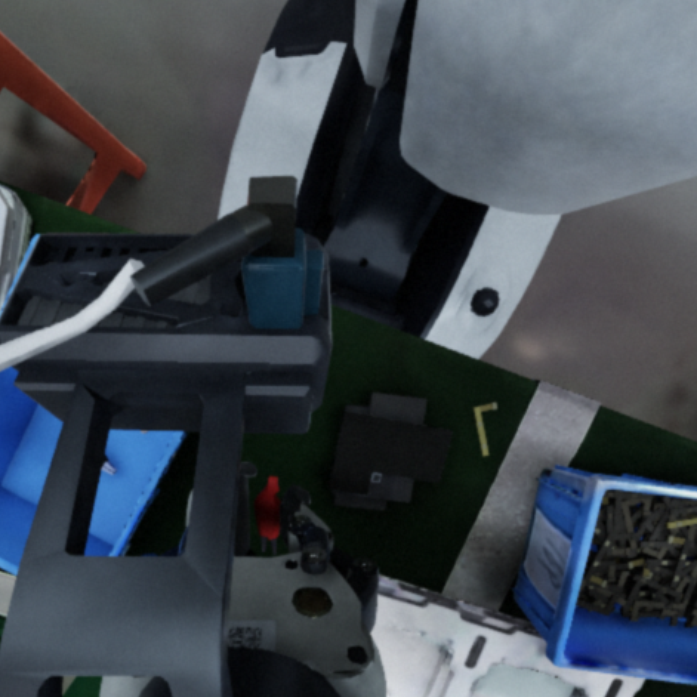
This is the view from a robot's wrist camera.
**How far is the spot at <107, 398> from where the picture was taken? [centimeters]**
5.9cm

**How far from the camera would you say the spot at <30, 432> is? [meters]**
0.225m

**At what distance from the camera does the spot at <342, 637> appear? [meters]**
0.083m

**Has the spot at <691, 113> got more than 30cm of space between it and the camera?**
no

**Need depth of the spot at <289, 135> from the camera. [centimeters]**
66.3cm

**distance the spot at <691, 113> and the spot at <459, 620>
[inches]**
12.5in

